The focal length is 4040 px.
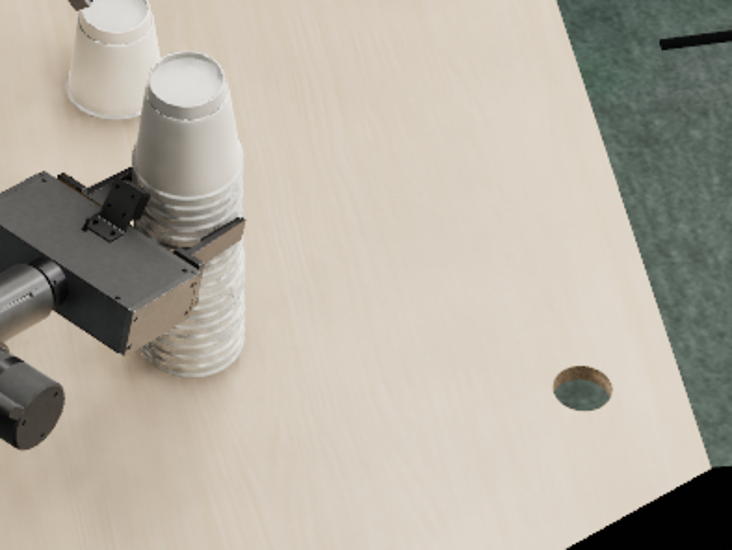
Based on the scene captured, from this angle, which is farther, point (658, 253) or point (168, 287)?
point (658, 253)

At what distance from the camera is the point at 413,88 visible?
353.8cm

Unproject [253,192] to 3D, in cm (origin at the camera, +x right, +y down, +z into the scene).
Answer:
(-9.6, -7.1, 344.8)

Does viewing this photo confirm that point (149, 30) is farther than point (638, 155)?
No

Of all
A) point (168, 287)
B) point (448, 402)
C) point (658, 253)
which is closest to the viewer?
point (168, 287)

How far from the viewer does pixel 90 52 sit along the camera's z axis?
136.17 inches

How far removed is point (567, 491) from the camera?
10.637ft

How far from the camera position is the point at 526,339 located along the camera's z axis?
334.9 centimetres

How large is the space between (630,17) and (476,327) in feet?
4.489

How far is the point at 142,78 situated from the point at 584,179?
1.279 ft

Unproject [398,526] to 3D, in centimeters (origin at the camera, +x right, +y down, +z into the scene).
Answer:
(2.6, 20.0, 321.2)

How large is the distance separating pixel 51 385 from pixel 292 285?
47.6 centimetres

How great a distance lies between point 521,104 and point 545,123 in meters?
0.030

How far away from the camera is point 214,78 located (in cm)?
310.9

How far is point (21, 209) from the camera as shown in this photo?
3.119 metres

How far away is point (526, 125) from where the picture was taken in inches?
138.31

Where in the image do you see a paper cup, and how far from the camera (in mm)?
(188, 166), 3120 mm

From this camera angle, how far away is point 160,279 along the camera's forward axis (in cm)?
308.2
